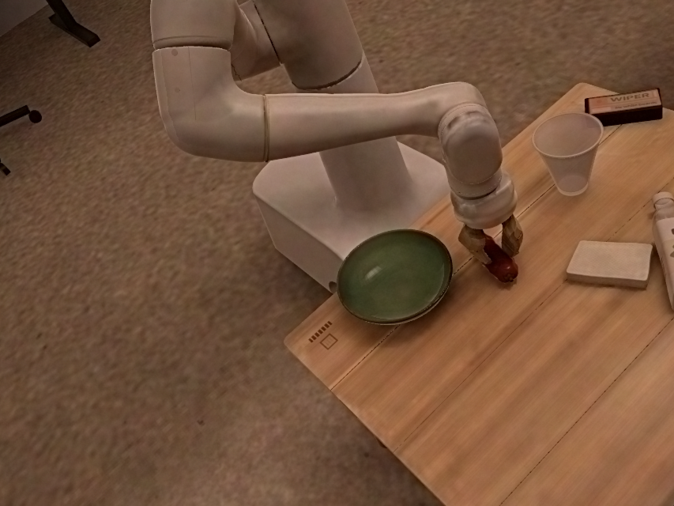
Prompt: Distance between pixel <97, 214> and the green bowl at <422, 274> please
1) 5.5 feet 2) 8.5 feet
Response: 1

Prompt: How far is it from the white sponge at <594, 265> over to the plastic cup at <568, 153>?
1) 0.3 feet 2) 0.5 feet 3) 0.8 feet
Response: 3

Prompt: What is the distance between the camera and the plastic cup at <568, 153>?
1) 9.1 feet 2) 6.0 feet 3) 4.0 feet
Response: 3

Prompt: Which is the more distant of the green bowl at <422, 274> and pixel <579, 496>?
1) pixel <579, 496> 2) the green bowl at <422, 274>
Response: 2

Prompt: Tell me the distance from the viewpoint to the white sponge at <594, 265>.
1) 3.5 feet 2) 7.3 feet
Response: 1

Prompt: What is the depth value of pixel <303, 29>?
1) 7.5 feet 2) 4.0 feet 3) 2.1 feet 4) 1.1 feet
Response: 2

